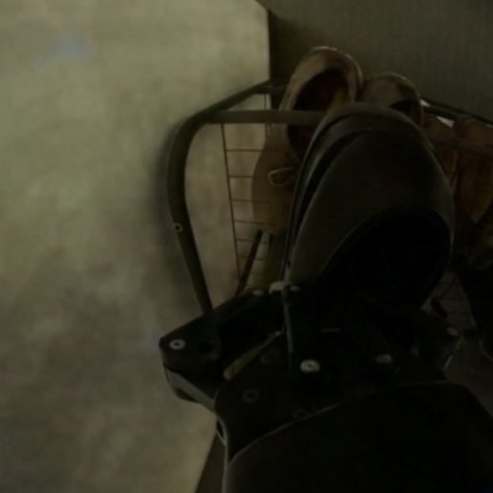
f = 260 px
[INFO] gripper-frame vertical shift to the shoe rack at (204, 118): up by 111 millimeters
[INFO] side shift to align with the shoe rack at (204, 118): left by 69 millimeters
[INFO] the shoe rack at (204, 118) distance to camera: 188 millimeters
